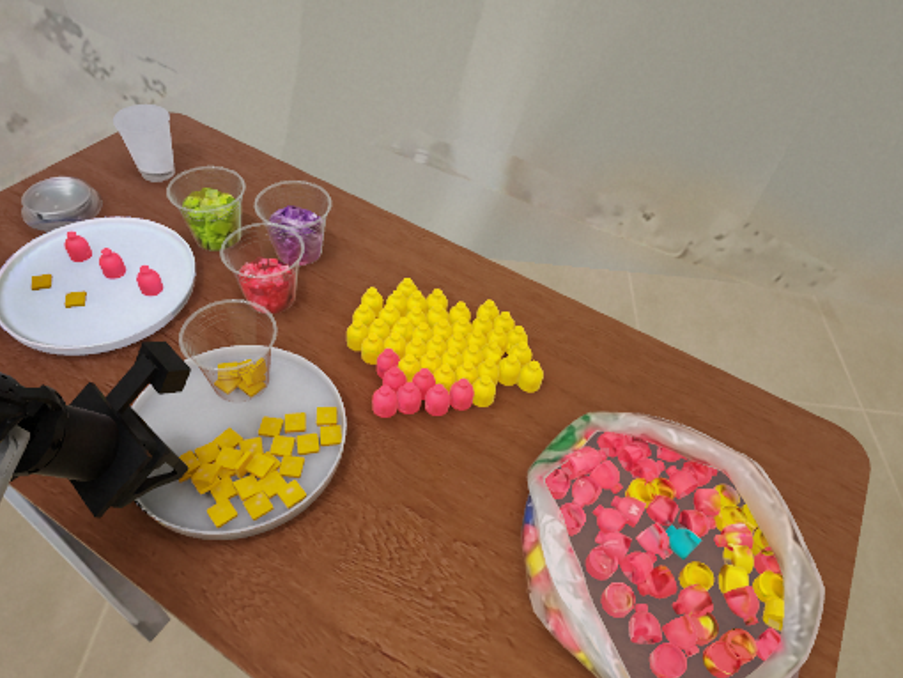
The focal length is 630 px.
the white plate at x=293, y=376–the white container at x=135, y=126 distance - 0.507 m
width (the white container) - 0.064 m
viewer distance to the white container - 0.939 m
